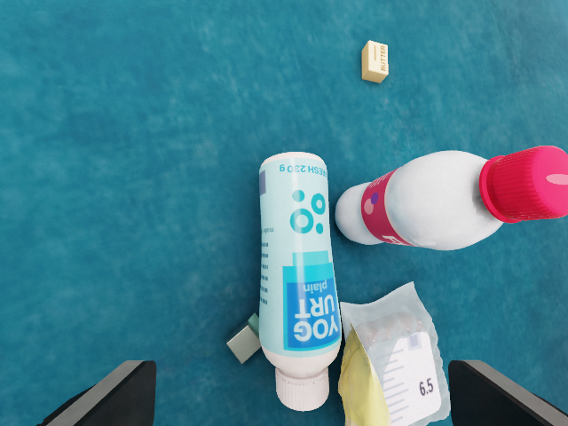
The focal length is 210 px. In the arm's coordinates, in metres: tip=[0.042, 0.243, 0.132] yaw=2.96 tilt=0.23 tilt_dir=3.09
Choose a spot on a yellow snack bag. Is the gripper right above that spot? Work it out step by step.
Yellow snack bag: pixel (358, 398)
Going straight down, the gripper lands at: (262, 294)
Error right in the picture ~ 0.055 m
Error up in the picture ~ -0.054 m
Picture right, in the arm's axes = (cos(yaw), sin(yaw)) = (cos(2.96), sin(2.96)) = (-0.984, 0.181)
Picture up, in the arm's axes = (-sin(yaw), cos(yaw)) = (-0.181, -0.984)
Move = error right * picture right + error up * picture up = 0.055 * (-0.984, 0.181) + (-0.054) * (-0.181, -0.984) = (-0.044, 0.063) m
New position = tip + move = (0.042, 0.243) + (-0.044, 0.063) = (-0.002, 0.306) m
Distance to move = sqrt((-0.044)**2 + 0.063**2) = 0.077 m
Lined up (within 0.02 m)? 0.077 >= 0.02, so no
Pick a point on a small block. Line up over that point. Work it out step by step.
Small block: pixel (374, 57)
Going straight down, the gripper lands at: (262, 294)
Error right in the picture ~ 0.130 m
Error up in the picture ~ 0.252 m
Picture right, in the arm's axes = (cos(yaw), sin(yaw)) = (cos(2.96), sin(2.96)) = (-0.984, 0.181)
Picture up, in the arm's axes = (-sin(yaw), cos(yaw)) = (-0.181, -0.984)
Move = error right * picture right + error up * picture up = 0.130 * (-0.984, 0.181) + 0.252 * (-0.181, -0.984) = (-0.174, -0.224) m
New position = tip + move = (0.042, 0.243) + (-0.174, -0.224) = (-0.132, 0.019) m
Distance to move = sqrt((-0.174)**2 + (-0.224)**2) = 0.284 m
Lined up already (within 0.02 m)? 0.284 >= 0.02, so no
